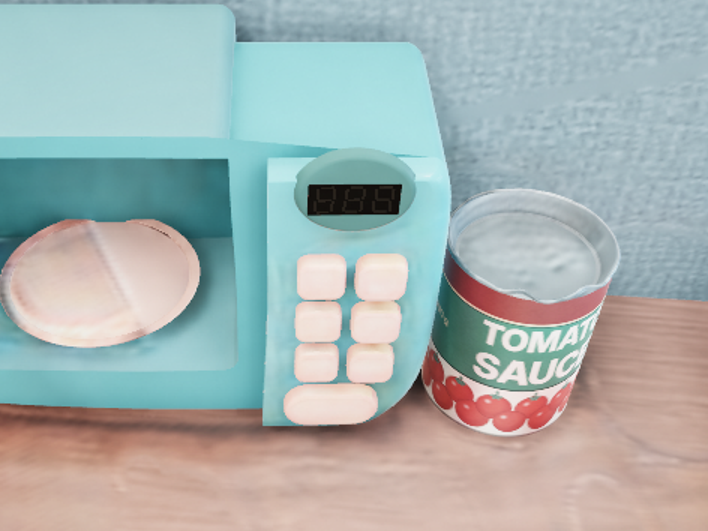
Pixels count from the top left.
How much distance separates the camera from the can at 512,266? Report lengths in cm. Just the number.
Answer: 36.5
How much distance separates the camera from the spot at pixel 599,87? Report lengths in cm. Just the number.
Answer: 40.6
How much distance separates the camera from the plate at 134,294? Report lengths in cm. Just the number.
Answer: 39.1
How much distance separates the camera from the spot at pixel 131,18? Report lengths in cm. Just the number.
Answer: 35.6
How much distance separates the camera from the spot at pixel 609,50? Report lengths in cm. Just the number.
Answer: 39.4
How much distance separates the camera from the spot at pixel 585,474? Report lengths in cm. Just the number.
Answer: 38.2
